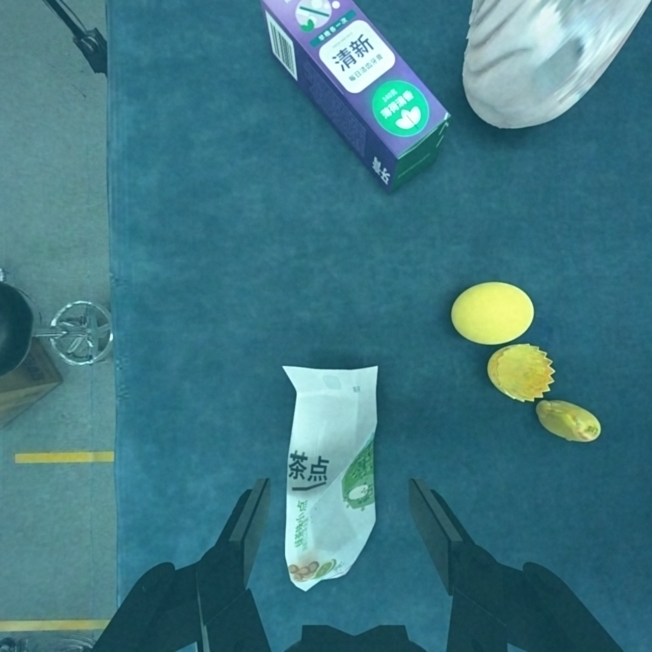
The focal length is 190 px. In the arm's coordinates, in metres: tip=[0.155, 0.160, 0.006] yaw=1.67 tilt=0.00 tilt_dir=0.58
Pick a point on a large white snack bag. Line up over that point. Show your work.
Large white snack bag: pixel (338, 481)
Going straight down, the gripper lands at: (338, 476)
Gap right in the image ≈ 0.002 m
Gap up in the image ≈ -0.017 m
Image right, in the arm's axes = (cos(yaw), sin(yaw)) = (cos(1.67), sin(1.67)) = (-0.099, 0.995)
Image up, in the arm's axes = (-sin(yaw), cos(yaw)) = (-0.995, -0.099)
Move = gap right · image right + gap up · image up = 0.002 · (-0.099, 0.995) + (-0.017) · (-0.995, -0.099) = (0.017, 0.004) m
Target = tip + move = (0.155, 0.160) + (0.017, 0.004) = (0.172, 0.164) m
Length of the move = √(0.017² + 0.004²) = 0.017 m
Lined up before the move (within 0.02 m)? 0.017 < 0.02, so yes
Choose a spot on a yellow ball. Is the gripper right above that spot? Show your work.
Yellow ball: pixel (497, 320)
Going straight down, the gripper lands at: (338, 476)
Gap right in the image ≈ 0.115 m
Gap up in the image ≈ 0.107 m
Image right, in the arm's axes = (cos(yaw), sin(yaw)) = (cos(1.67), sin(1.67)) = (-0.099, 0.995)
Image up, in the arm's axes = (-sin(yaw), cos(yaw)) = (-0.995, -0.099)
Move = gap right · image right + gap up · image up = 0.115 · (-0.099, 0.995) + 0.107 · (-0.995, -0.099) = (-0.118, 0.104) m
Target = tip + move = (0.155, 0.160) + (-0.118, 0.104) = (0.037, 0.264) m
Length of the move = √((-0.118)² + 0.104²) = 0.157 m
Lined up (within 0.02 m)? 0.157 ≥ 0.02, so no
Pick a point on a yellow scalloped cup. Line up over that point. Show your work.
Yellow scalloped cup: pixel (521, 367)
Going straight down, the gripper lands at: (338, 476)
Gap right in the image ≈ 0.173 m
Gap up in the image ≈ 0.066 m
Image right, in the arm's axes = (cos(yaw), sin(yaw)) = (cos(1.67), sin(1.67)) = (-0.099, 0.995)
Image up, in the arm's axes = (-sin(yaw), cos(yaw)) = (-0.995, -0.099)
Move = gap right · image right + gap up · image up = 0.173 · (-0.099, 0.995) + 0.066 · (-0.995, -0.099) = (-0.083, 0.166) m
Target = tip + move = (0.155, 0.160) + (-0.083, 0.166) = (0.072, 0.326) m
Length of the move = √((-0.083)² + 0.166²) = 0.186 m
Lined up before the move (within 0.02 m)? 0.186 ≥ 0.02, so no
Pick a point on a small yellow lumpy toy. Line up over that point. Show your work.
Small yellow lumpy toy: pixel (571, 415)
Going straight down, the gripper lands at: (338, 476)
Gap right in the image ≈ 0.195 m
Gap up in the image ≈ 0.030 m
Image right, in the arm's axes = (cos(yaw), sin(yaw)) = (cos(1.67), sin(1.67)) = (-0.099, 0.995)
Image up, in the arm's axes = (-sin(yaw), cos(yaw)) = (-0.995, -0.099)
Move = gap right · image right + gap up · image up = 0.195 · (-0.099, 0.995) + 0.030 · (-0.995, -0.099) = (-0.049, 0.191) m
Target = tip + move = (0.155, 0.160) + (-0.049, 0.191) = (0.106, 0.351) m
Length of the move = √((-0.049)² + 0.191²) = 0.197 m
Lined up before the move (within 0.02 m)? 0.197 ≥ 0.02, so no
